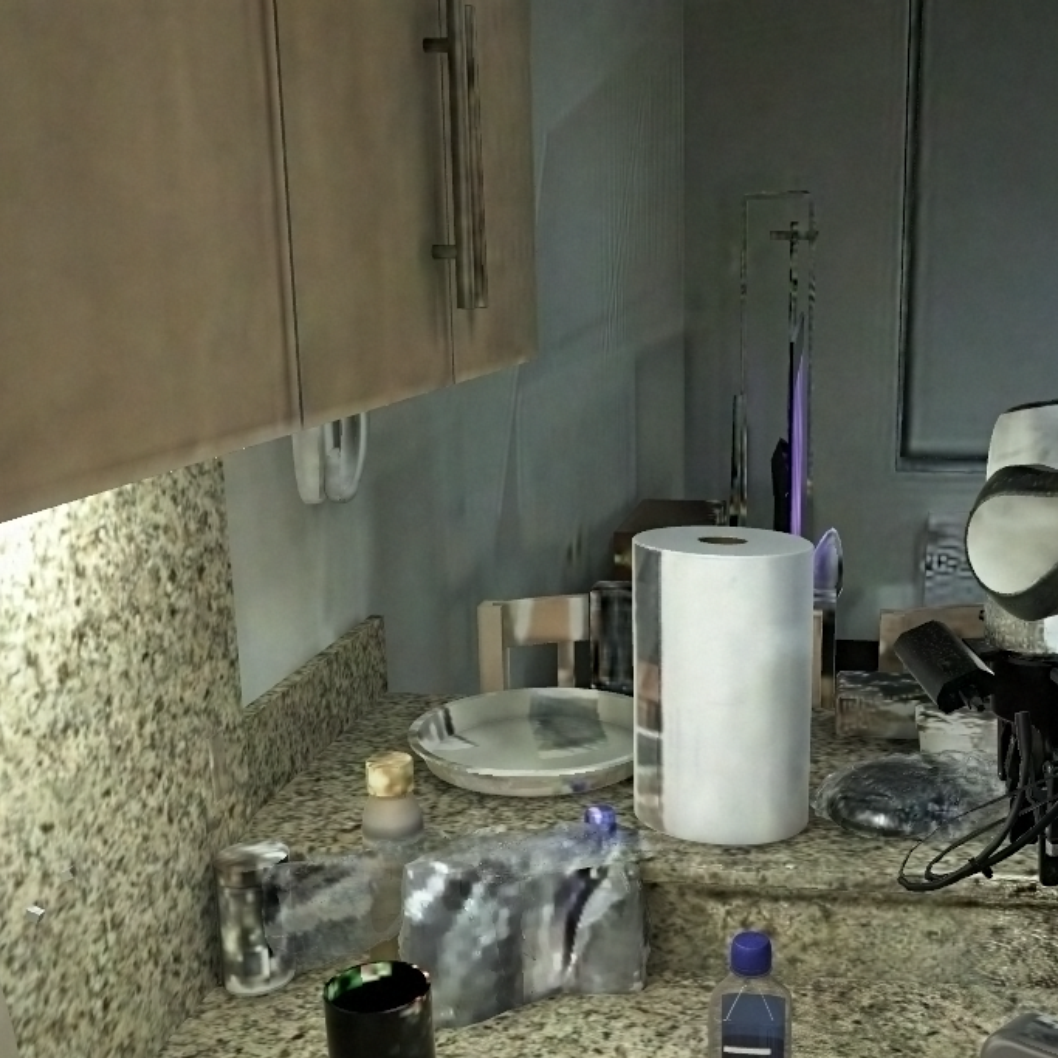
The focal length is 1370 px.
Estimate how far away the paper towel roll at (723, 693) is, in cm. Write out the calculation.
Actual size ≈ 31.1 cm
Edges: (723, 526), (723, 845)
Apparent size = 845 − 526 = 319 px
Depth = focal length × actual size ÷ apparent size = 1370 × 31.1 ÷ 319 = 133.6 cm
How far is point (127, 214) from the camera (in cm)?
53.2
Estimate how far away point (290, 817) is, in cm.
139.2
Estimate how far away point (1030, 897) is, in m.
1.26
